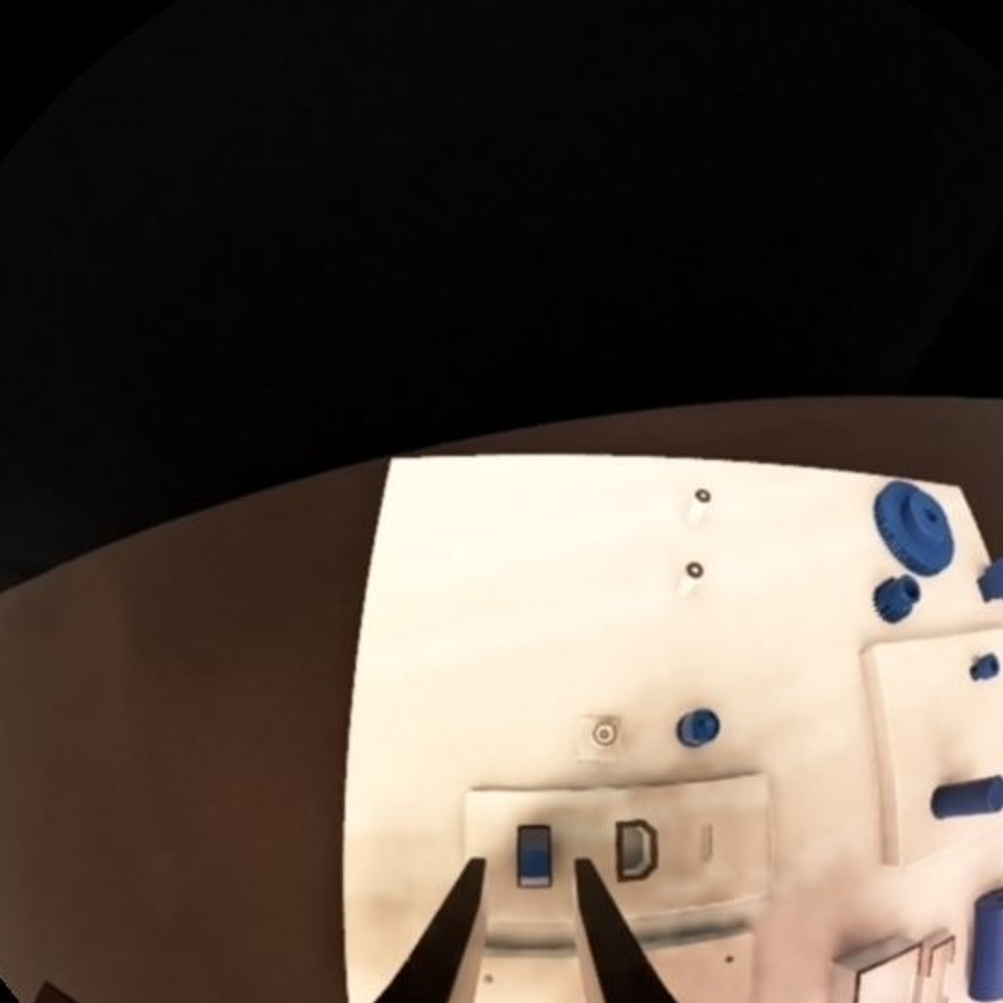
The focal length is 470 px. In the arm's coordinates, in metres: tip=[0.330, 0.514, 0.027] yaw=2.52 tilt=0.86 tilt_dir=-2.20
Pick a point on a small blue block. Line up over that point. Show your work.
Small blue block: pixel (536, 861)
Spot straight below the gripper: (532, 851)
Gap right in the picture ≈ 0.002 m
Gap up in the picture ≈ -0.003 m
Picture right, in the arm's axes = (cos(yaw), sin(yaw)) = (cos(2.52), sin(2.52)) = (-0.813, 0.582)
Picture up, in the arm's axes = (-sin(yaw), cos(yaw)) = (-0.582, -0.813)
Move = gap right × picture right + gap up × picture up = 0.002 × (-0.813, 0.582) + (-0.003) × (-0.582, -0.813) = (0.000, 0.004) m
Goal = tip + move = (0.330, 0.514) + (0.000, 0.004) = (0.330, 0.518) m
Length of the move = √(0.000² + 0.004²) = 0.004 m
Lined up before the move (within 0.02 m)? 0.004 < 0.02, so yes
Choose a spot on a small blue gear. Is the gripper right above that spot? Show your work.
Small blue gear: pixel (901, 601)
Spot straight below the gripper: (532, 851)
Gap right in the picture ≈ 0.180 m
Gap up in the picture ≈ 0.090 m
Picture right, in the arm's axes = (cos(yaw), sin(yaw)) = (cos(2.52), sin(2.52)) = (-0.813, 0.582)
Picture up, in the arm's axes = (-sin(yaw), cos(yaw)) = (-0.582, -0.813)
Move = gap right × picture right + gap up × picture up = 0.180 × (-0.813, 0.582) + 0.090 × (-0.582, -0.813) = (-0.199, 0.032) m
Goal = tip + move = (0.330, 0.514) + (-0.199, 0.032) = (0.131, 0.546) m
Length of the move = √((-0.199)² + 0.032²) = 0.202 m
Lined up (within 0.02 m)? 0.202 ≥ 0.02, so no
